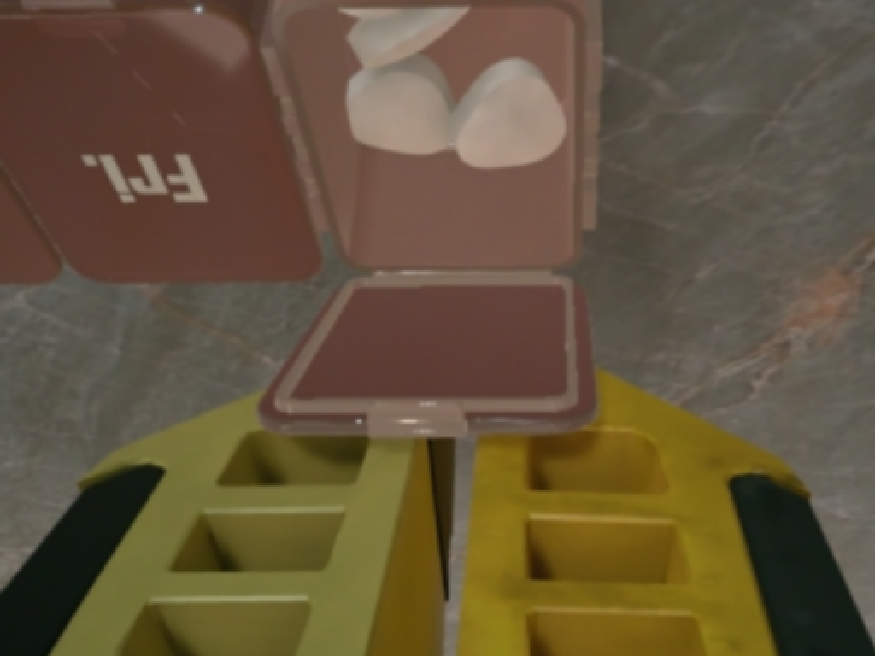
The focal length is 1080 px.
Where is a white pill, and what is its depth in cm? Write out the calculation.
Location: (387, 110)
Edge pixels: (347, 103), (454, 103)
Apparent size = 454 - 347 = 107 px
Actual size: about 1.2 cm
Distance from the camera = focal length * actual size / apparent size = 1080 * 1.2 / 107 = 12.1 cm
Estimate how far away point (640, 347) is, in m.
0.176
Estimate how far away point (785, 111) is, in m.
0.131
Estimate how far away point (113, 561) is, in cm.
7.3
